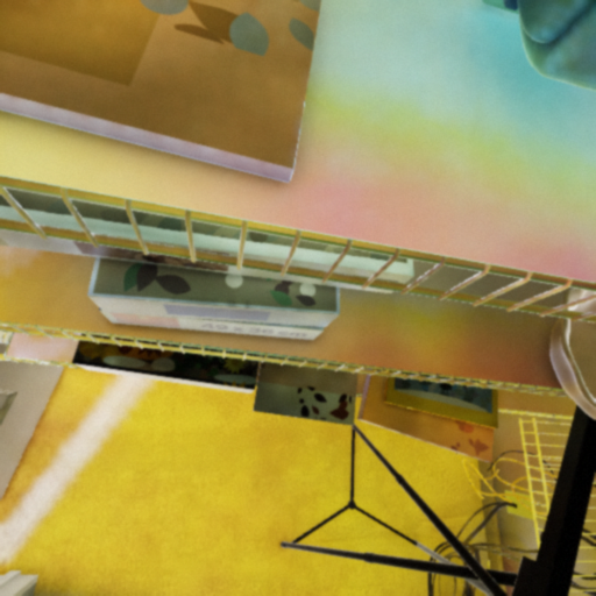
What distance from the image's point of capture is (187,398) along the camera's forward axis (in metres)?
1.277

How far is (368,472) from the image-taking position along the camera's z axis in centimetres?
132.4

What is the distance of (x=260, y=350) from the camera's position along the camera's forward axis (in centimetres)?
43.1

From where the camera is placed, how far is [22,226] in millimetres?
183

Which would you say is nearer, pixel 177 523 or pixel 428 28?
pixel 428 28

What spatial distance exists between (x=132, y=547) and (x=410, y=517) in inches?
37.19

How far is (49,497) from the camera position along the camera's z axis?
110.2 cm

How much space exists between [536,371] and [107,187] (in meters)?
0.567

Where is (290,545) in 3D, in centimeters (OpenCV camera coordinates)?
(-2.4, 78.4, 113.1)

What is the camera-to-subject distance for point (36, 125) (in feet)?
0.508

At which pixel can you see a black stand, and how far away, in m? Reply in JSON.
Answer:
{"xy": [555, 545], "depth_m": 0.511}

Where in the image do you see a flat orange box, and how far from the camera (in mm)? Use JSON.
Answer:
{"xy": [424, 426], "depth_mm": 722}

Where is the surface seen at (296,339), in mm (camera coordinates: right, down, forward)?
(-2, 52, 445)

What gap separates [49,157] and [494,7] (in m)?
0.319

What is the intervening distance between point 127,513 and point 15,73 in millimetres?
1322

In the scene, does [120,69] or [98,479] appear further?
[98,479]

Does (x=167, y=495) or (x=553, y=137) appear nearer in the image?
(x=553, y=137)

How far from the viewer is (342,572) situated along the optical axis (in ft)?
3.936

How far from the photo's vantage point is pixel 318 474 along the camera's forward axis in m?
1.285
